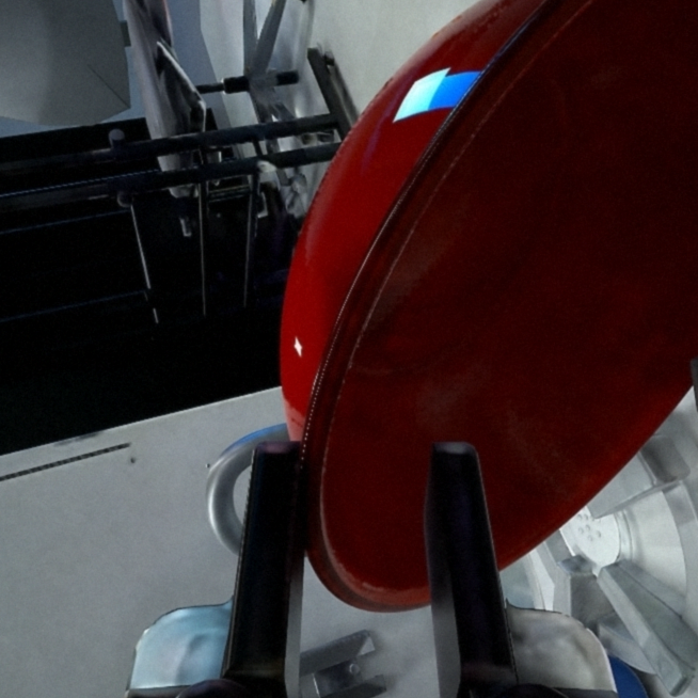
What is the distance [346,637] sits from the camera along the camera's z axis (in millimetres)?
536

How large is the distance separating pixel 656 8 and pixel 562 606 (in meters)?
0.25

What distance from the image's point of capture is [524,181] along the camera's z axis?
0.19 meters

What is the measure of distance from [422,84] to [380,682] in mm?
514

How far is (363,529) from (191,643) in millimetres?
77

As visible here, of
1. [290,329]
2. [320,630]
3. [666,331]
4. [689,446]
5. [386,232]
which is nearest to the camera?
[386,232]

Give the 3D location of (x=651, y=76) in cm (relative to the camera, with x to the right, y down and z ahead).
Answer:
(7.4, -6.6, 16.7)

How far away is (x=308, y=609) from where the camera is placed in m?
0.55

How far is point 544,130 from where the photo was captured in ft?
0.59

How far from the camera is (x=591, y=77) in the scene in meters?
0.17

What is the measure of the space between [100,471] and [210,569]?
0.12 m

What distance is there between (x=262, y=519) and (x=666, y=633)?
210 millimetres

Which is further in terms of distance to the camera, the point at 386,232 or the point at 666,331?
the point at 666,331

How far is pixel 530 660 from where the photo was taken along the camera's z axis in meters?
0.08

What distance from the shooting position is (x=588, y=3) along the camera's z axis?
85 mm

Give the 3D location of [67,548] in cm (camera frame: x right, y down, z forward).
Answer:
(-22.1, 15.7, 53.2)

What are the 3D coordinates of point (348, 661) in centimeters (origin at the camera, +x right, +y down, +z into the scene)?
(-0.1, 24.7, 53.4)

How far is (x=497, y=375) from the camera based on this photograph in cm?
21.1

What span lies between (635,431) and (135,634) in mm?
446

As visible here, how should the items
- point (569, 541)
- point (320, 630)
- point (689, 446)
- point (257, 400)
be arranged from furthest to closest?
point (257, 400)
point (320, 630)
point (569, 541)
point (689, 446)

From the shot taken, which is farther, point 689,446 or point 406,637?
point 406,637

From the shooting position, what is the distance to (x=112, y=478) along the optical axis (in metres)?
0.56

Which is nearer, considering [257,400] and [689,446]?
[689,446]
